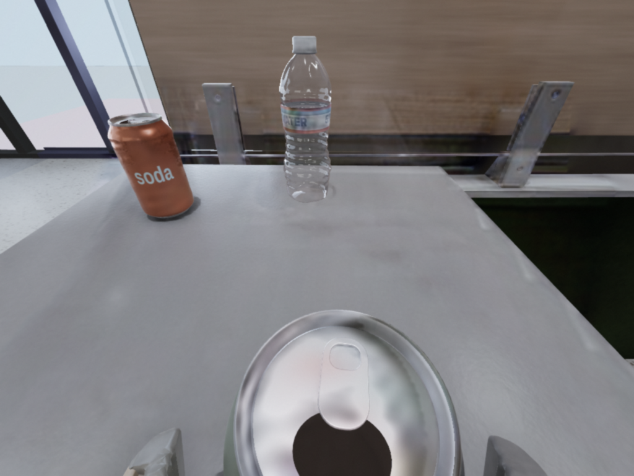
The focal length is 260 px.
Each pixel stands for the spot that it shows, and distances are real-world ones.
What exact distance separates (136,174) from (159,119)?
0.07m

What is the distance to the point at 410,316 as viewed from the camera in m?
0.23

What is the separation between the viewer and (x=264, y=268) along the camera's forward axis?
0.896ft

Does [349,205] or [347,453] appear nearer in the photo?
[347,453]

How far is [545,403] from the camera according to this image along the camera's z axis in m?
0.17

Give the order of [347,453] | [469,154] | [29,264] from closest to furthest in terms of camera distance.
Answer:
[347,453], [29,264], [469,154]

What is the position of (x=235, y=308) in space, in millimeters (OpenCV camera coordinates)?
(-74, 64, 233)

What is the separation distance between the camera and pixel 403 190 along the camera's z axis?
416mm

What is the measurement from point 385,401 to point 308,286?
0.19 metres

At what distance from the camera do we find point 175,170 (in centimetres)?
32.1

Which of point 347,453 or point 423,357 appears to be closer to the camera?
point 423,357

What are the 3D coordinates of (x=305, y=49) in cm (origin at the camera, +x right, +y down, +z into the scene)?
(-1.3, -20.6, 28.1)

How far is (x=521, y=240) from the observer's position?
68.6 cm

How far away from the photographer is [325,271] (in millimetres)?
270

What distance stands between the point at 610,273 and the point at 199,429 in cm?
111.9

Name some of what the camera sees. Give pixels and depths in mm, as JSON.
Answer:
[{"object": "clear plastic water bottle", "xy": [311, 154], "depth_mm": 337}, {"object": "red soda can", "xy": [149, 165], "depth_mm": 297}]

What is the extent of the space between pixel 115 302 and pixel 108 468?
0.14m

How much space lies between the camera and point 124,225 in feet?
1.10
